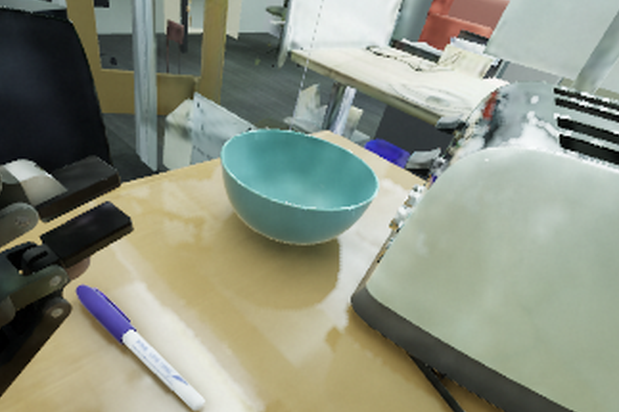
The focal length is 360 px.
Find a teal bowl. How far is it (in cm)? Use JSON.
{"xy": [292, 198], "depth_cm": 46.1}
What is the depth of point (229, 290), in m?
0.334
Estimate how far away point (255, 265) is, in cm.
36.5
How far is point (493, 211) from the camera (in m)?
0.230
